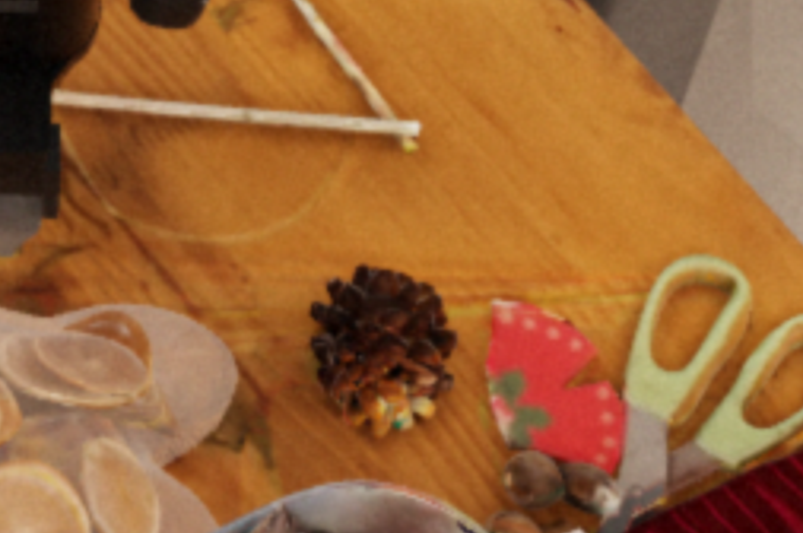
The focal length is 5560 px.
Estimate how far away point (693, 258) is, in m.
2.231
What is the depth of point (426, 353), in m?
2.152
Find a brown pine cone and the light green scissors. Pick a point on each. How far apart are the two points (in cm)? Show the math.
Brown pine cone: pixel (391, 366), depth ≈ 215.4 cm
Light green scissors: pixel (652, 410), depth ≈ 218.9 cm
Difference across the image ≈ 10.7 cm
Depth difference = 218.9 - 215.4 = 3.5 cm
Total distance = sqrt(difference across the image^2 + depth difference^2) = sqrt(10.7^2 + 3.5^2) = 11.3 cm
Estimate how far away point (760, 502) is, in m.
2.147
